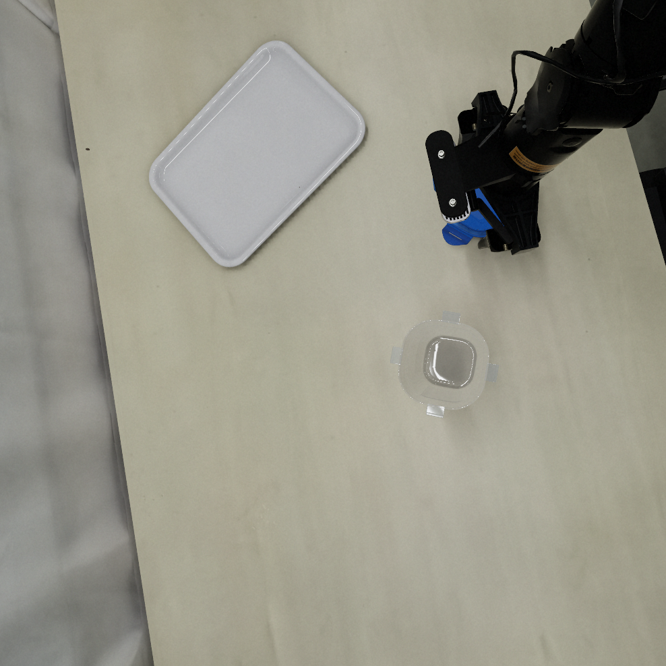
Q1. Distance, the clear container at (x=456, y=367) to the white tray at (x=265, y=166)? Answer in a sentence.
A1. The distance of the clear container at (x=456, y=367) from the white tray at (x=265, y=166) is about 348 mm.

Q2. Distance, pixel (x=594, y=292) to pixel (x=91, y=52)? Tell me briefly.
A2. The distance of pixel (x=594, y=292) from pixel (x=91, y=52) is about 753 mm.

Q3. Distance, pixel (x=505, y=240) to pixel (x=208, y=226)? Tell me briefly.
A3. The distance of pixel (x=505, y=240) from pixel (x=208, y=226) is about 381 mm.

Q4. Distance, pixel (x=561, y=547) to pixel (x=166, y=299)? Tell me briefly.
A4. The distance of pixel (x=561, y=547) from pixel (x=166, y=299) is about 560 mm.

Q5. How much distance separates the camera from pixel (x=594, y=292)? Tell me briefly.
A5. Pixel (x=594, y=292) has a depth from the camera of 565 mm.

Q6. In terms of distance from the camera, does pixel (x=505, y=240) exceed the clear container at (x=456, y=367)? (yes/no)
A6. no

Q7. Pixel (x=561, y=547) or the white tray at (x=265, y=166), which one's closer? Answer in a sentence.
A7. Of the white tray at (x=265, y=166) and pixel (x=561, y=547), the camera is closer to pixel (x=561, y=547).

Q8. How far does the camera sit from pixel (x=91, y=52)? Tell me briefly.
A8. Pixel (x=91, y=52) sits 747 mm from the camera.

